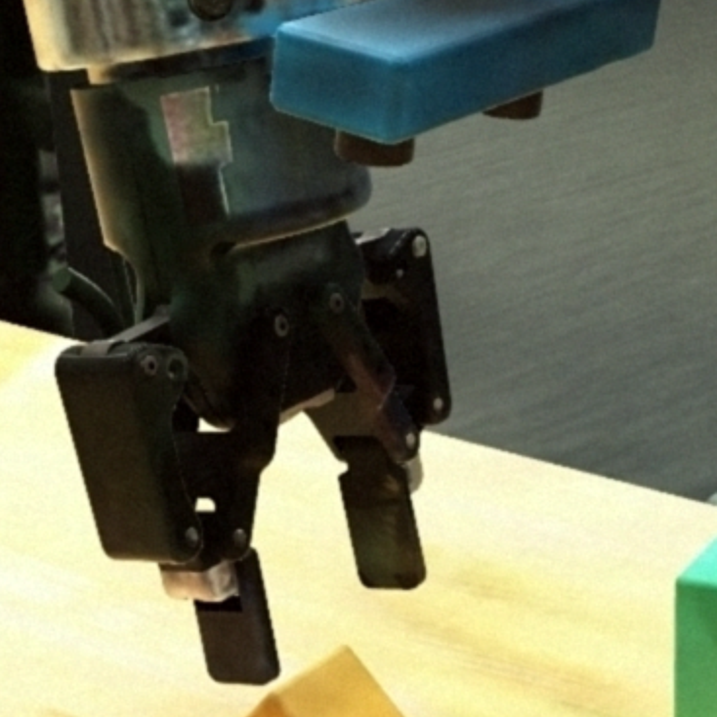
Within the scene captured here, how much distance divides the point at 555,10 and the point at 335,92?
7.6cm

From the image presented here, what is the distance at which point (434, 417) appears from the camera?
2.136ft

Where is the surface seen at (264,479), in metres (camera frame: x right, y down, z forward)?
(-0.040, 0.051, 0.923)

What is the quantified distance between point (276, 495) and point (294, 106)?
415 millimetres

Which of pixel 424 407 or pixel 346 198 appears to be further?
pixel 424 407

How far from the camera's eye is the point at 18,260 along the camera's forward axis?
228.8 centimetres

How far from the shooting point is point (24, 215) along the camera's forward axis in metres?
2.278

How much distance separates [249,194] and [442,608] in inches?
10.52

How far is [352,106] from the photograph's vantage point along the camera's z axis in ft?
1.630

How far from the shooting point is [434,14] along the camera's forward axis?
526mm

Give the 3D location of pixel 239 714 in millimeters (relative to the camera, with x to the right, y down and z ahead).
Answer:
(-39, 116, 712)

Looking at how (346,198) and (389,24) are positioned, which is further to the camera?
(346,198)

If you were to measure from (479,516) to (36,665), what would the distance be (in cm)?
20.2

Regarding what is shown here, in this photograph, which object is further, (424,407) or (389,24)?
(424,407)

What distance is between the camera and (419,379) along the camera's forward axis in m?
0.650

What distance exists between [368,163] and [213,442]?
10.1 cm

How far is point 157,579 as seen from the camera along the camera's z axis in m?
0.824

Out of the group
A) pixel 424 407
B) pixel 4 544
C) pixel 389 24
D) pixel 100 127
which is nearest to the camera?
pixel 389 24

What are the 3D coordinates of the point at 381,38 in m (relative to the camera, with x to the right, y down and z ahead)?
(0.005, -0.073, 0.500)

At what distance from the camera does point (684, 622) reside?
2.021 feet

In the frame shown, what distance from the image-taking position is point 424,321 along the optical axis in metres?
0.648

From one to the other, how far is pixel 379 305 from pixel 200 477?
10.6 cm

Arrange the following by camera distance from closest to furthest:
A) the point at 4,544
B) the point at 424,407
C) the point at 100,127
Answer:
the point at 100,127, the point at 424,407, the point at 4,544
